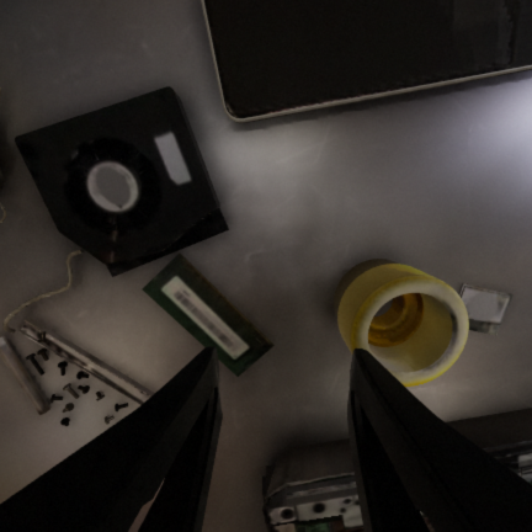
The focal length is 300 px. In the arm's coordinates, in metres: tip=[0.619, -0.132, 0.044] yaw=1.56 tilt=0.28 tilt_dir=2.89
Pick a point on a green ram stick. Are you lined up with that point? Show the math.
Green ram stick: at (177, 283)
Going straight down, the gripper lands at: (274, 300)
Gap right in the picture ≈ -0.048 m
Gap up in the picture ≈ 0.010 m
Picture right, in the arm's axes = (cos(yaw), sin(yaw)) = (cos(1.56), sin(1.56)) = (0.011, 1.000)
Picture up, in the arm's axes = (-sin(yaw), cos(yaw)) = (-1.000, 0.011)
Move = gap right × picture right + gap up × picture up = -0.048 × (0.011, 1.000) + 0.010 × (-1.000, 0.011) = (-0.011, -0.048) m
Goal = tip + move = (0.619, -0.132) + (-0.011, -0.048) = (0.608, -0.180) m
Distance to move = √((-0.011)² + (-0.048)²) = 0.049 m
Lined up (within 0.02 m)? 0.049 ≥ 0.02, so no
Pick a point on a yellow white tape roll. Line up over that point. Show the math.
Yellow white tape roll: at (354, 324)
Going straight down, the gripper lands at: (274, 300)
Gap right in the picture ≈ 0.030 m
Gap up in the picture ≈ 0.003 m
Picture right, in the arm's axes = (cos(yaw), sin(yaw)) = (cos(1.56), sin(1.56)) = (0.011, 1.000)
Picture up, in the arm's axes = (-sin(yaw), cos(yaw)) = (-1.000, 0.011)
Move = gap right × picture right + gap up × picture up = 0.030 × (0.011, 1.000) + 0.003 × (-1.000, 0.011) = (-0.003, 0.030) m
Goal = tip + move = (0.619, -0.132) + (-0.003, 0.030) = (0.616, -0.102) m
Distance to move = √((-0.003)² + 0.030²) = 0.030 m
Lined up before the move (within 0.02 m)? 0.030 ≥ 0.02, so no
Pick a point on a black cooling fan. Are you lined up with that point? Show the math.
Black cooling fan: at (118, 213)
Going straight down, the gripper lands at: (274, 300)
Gap right in the picture ≈ -0.069 m
Gap up in the picture ≈ 0.045 m
Picture right, in the arm's axes = (cos(yaw), sin(yaw)) = (cos(1.56), sin(1.56)) = (0.011, 1.000)
Picture up, in the arm's axes = (-sin(yaw), cos(yaw)) = (-1.000, 0.011)
Move = gap right × picture right + gap up × picture up = -0.069 × (0.011, 1.000) + 0.045 × (-1.000, 0.011) = (-0.046, -0.069) m
Goal = tip + move = (0.619, -0.132) + (-0.046, -0.069) = (0.573, -0.201) m
Distance to move = √((-0.046)² + (-0.069)²) = 0.083 m
Lined up (within 0.02 m)? 0.083 ≥ 0.02, so no
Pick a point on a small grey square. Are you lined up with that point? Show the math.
Small grey square: at (478, 304)
Going straight down, the gripper lands at: (274, 300)
Gap right in the picture ≈ 0.108 m
Gap up in the picture ≈ -0.003 m
Picture right, in the arm's axes = (cos(yaw), sin(yaw)) = (cos(1.56), sin(1.56)) = (0.011, 1.000)
Picture up, in the arm's axes = (-sin(yaw), cos(yaw)) = (-1.000, 0.011)
Move = gap right × picture right + gap up × picture up = 0.108 × (0.011, 1.000) + (-0.003) × (-1.000, 0.011) = (0.004, 0.108) m
Goal = tip + move = (0.619, -0.132) + (0.004, 0.108) = (0.623, -0.024) m
Distance to move = √(0.004² + 0.108²) = 0.108 m
Lined up (within 0.02 m)? 0.108 ≥ 0.02, so no
